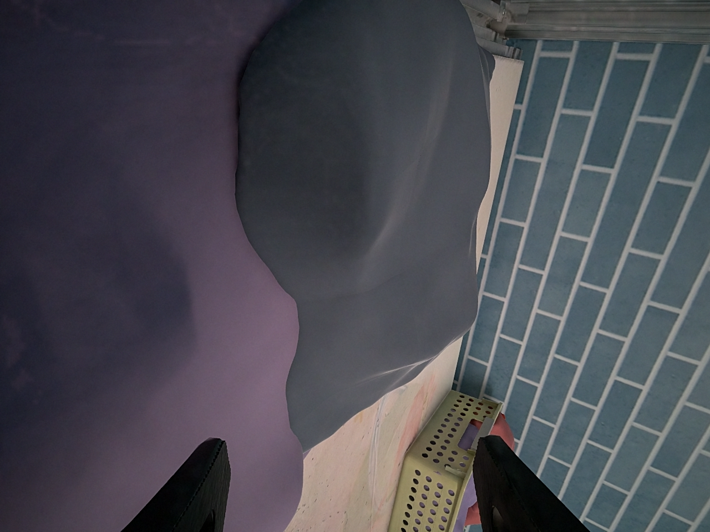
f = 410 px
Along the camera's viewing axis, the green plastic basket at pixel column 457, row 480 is 20.1 inches out.
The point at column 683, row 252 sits 19.5 inches from the camera.
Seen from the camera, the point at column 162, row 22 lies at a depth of 3.5 inches.
